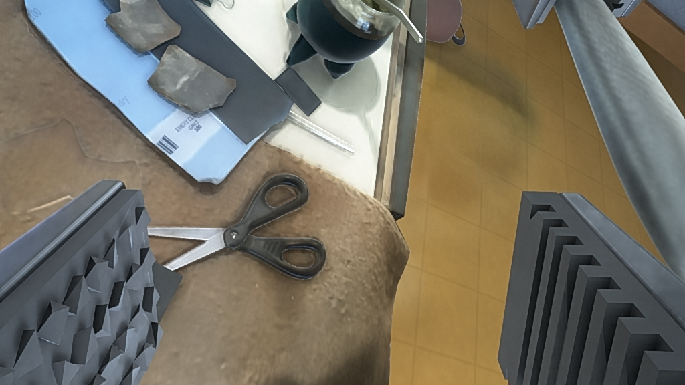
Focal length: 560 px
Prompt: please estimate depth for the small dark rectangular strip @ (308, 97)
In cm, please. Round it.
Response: approximately 58 centimeters

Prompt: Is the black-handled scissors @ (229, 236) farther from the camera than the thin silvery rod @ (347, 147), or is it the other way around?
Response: the thin silvery rod

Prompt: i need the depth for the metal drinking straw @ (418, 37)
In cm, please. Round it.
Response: approximately 46 centimeters

